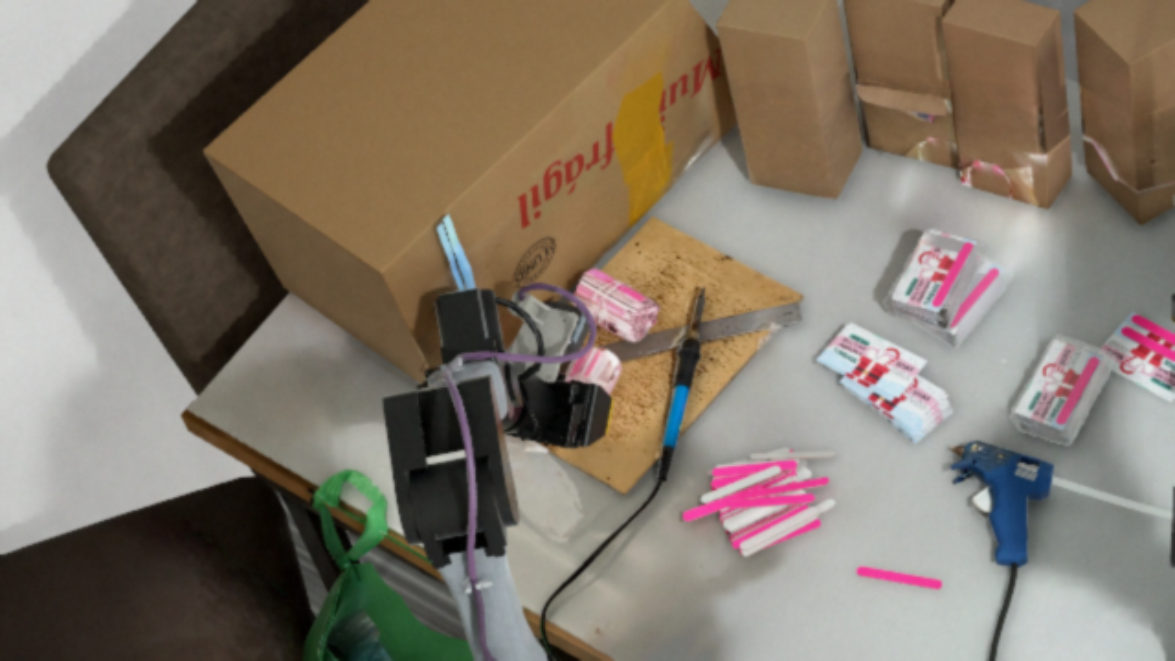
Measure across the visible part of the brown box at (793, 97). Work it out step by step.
Real span ≈ 12.0 cm
Edge pixels: (734, 108), (851, 87)
Span in the image = √((851 - 734)² + (108 - 87)²) = 119 px
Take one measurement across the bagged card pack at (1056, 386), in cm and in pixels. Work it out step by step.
Real span ≈ 6.3 cm
Edge pixels: (1033, 374), (1092, 406)
Span in the image = √((1092 - 1033)² + (406 - 374)²) = 67 px
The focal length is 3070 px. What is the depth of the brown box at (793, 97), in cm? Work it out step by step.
Distance from the camera = focal length · real span / span in the image = 3070 · 12.0 / 119 = 309.6 cm
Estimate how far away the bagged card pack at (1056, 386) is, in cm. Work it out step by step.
Distance from the camera = focal length · real span / span in the image = 3070 · 6.3 / 67 = 288.7 cm
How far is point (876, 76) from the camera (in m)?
3.019
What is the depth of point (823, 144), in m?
3.018
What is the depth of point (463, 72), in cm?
289.4
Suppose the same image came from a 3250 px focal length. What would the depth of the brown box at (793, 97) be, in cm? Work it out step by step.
Distance from the camera = focal length · real span / span in the image = 3250 · 12.0 / 119 = 327.7 cm
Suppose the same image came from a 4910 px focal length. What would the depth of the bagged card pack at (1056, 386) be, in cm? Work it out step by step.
Distance from the camera = focal length · real span / span in the image = 4910 · 6.3 / 67 = 461.7 cm
